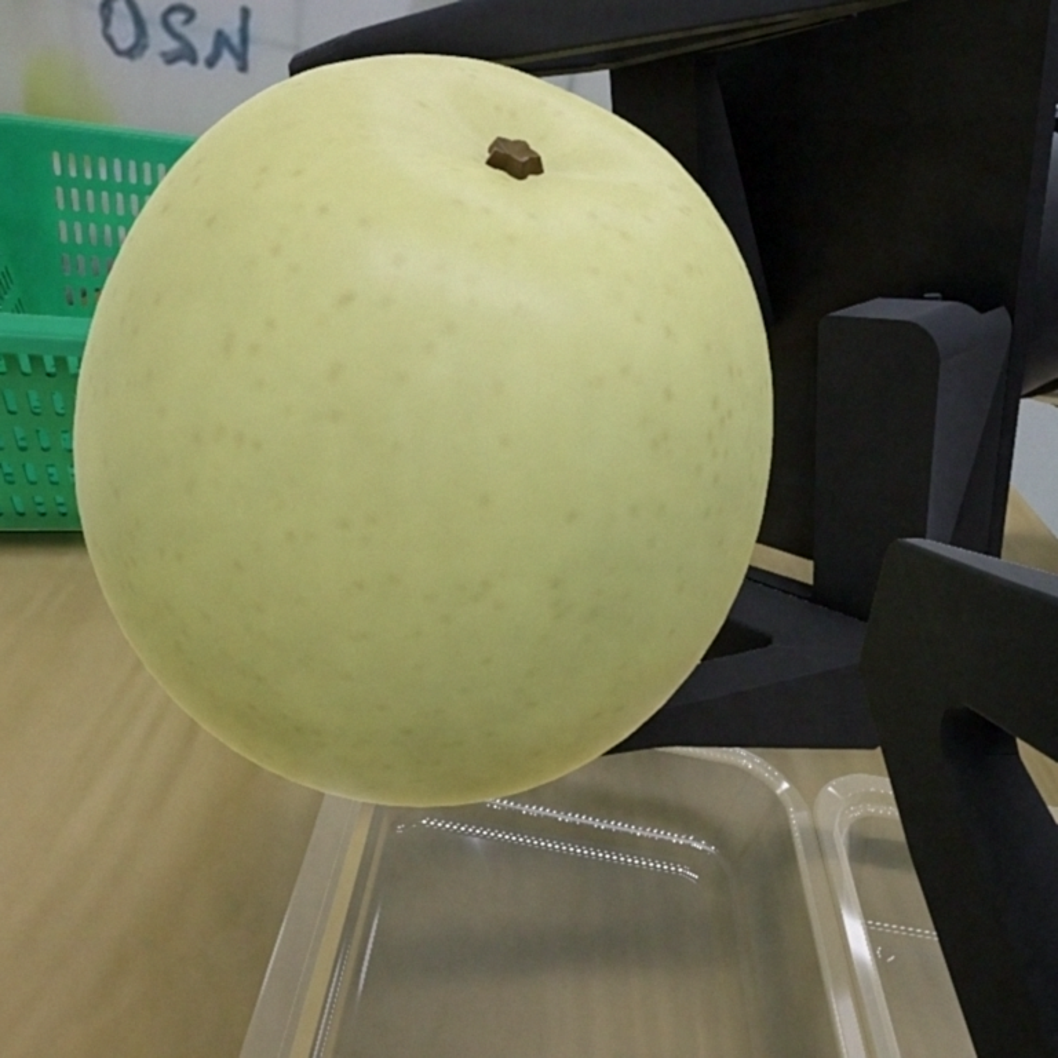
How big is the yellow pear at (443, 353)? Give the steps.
Real span ≈ 6.8 cm
Edge pixels: (333, 794), (514, 70)
Span in pixels = sqrt((514 - 333)^2 + (794 - 70)^2) = 746 px
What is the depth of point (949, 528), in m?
0.144
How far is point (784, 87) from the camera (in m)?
0.149
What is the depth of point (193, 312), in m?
0.062
